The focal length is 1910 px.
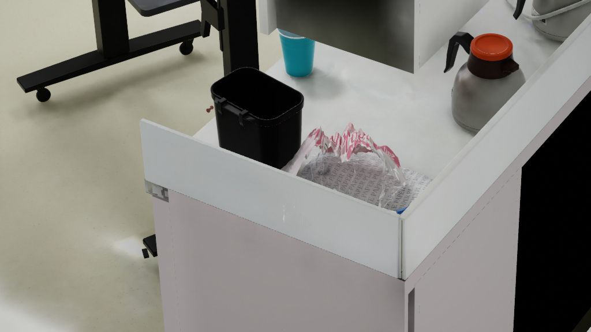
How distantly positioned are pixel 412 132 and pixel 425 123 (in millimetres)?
44

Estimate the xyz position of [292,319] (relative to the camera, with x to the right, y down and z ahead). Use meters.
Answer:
(-0.007, 0.322, 3.999)

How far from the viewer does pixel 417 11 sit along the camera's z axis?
11.135 feet

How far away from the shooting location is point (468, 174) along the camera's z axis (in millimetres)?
3847

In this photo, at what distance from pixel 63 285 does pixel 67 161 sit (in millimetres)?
548

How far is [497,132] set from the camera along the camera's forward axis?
12.813 ft

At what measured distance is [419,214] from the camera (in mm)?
3696

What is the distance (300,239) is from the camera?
3.85 meters

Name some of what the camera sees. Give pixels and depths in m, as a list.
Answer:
- power cord (562, 9): 4.316 m

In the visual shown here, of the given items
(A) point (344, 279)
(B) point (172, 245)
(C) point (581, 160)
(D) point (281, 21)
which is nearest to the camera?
(D) point (281, 21)

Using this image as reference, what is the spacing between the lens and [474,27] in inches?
174.86

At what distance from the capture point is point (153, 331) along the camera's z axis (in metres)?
4.92

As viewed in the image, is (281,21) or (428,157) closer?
(281,21)

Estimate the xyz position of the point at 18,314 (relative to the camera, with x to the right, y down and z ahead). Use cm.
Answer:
(-72.4, 38.9, 499.4)

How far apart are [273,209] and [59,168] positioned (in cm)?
176.6

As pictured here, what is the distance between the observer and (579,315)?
192.55 inches

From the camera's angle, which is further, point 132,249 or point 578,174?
point 132,249

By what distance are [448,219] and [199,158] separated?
52.1cm
